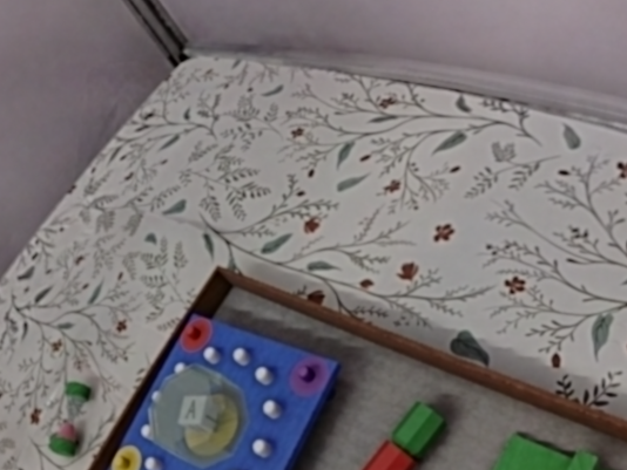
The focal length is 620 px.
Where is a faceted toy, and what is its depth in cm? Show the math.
Pixel: (418, 437)
Opposite edges: (402, 450), (434, 410)
Apparent span = sqrt((434 - 402)^2 + (450 - 410)^2) = 51 px
Physical span: about 3.0 cm
Depth = focal length * physical span / apparent span = 620 * 3.0 / 51 = 36.5 cm
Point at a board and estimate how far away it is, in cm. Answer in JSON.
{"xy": [222, 462], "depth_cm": 38.6}
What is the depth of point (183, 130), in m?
0.67
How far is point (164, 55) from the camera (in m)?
0.80
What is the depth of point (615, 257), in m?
0.40
